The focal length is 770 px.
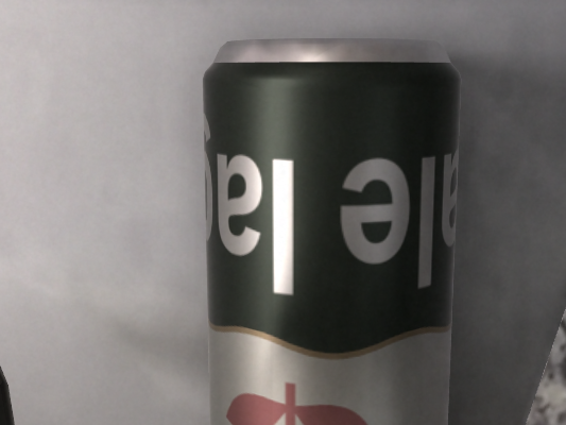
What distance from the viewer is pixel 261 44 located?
0.152 meters

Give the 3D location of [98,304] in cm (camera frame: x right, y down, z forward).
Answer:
(-5.2, 2.6, 21.8)

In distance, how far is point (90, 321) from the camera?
219 mm

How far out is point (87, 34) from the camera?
0.671 feet

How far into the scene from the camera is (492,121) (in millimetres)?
197

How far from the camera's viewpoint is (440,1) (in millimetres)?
193

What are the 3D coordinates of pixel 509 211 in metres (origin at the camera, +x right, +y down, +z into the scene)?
(0.059, 0.000, 0.201)

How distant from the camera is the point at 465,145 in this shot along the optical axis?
0.199 meters

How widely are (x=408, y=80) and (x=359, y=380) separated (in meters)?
0.060

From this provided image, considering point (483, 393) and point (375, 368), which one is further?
point (483, 393)

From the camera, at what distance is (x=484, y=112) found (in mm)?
197

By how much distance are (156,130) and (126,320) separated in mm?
55

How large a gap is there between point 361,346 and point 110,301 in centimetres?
9.1

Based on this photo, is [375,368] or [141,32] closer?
[375,368]

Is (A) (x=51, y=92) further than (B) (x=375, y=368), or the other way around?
(A) (x=51, y=92)

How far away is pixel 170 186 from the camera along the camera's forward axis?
0.210m

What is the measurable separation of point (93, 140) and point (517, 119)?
0.369 ft

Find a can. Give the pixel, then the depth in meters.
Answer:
(323, 330), 0.153 meters
